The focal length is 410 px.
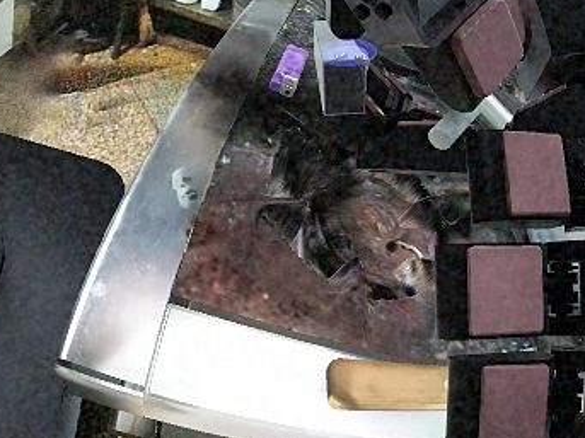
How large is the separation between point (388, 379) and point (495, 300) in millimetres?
138

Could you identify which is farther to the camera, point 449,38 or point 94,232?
point 94,232

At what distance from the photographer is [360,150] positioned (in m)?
0.183

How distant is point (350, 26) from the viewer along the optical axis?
0.511 feet

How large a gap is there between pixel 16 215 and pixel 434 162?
656 millimetres

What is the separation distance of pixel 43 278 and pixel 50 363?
12.7 cm

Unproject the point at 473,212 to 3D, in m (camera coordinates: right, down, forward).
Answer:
(0.048, -0.002, 0.104)

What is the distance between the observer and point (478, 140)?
0.339 ft

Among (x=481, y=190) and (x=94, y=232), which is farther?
(x=94, y=232)

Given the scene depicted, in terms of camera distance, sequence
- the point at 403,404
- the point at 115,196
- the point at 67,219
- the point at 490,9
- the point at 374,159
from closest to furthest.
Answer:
the point at 490,9 → the point at 374,159 → the point at 403,404 → the point at 67,219 → the point at 115,196

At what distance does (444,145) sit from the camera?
106 millimetres

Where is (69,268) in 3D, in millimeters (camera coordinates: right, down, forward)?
(-341, 64, 566)

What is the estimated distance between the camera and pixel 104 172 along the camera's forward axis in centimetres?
68.4

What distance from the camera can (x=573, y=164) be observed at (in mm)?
104

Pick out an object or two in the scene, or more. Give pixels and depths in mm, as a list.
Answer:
- scraper [365, 389]: 207 mm
- purple lighter [292, 74]: 365 mm
- grey square metal tube [340, 72]: 188 mm

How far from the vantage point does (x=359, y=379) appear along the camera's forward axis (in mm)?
210

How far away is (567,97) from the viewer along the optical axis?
0.142 metres

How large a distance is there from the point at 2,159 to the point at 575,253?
0.809 meters
